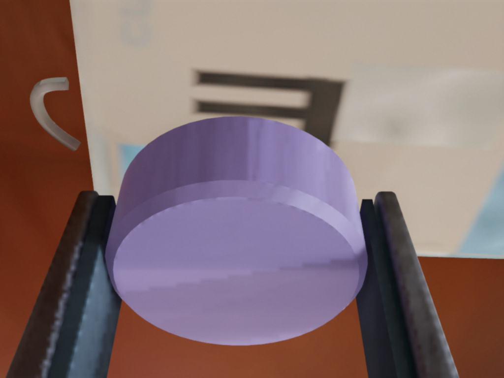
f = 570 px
(1) Estimate the distance between the camera and the purple lid. Give it in cm.
Solution: 10.0 cm from the camera.
(2) Wider than 6.8 cm? I mean the purple lid. (Y/N)
Solution: N
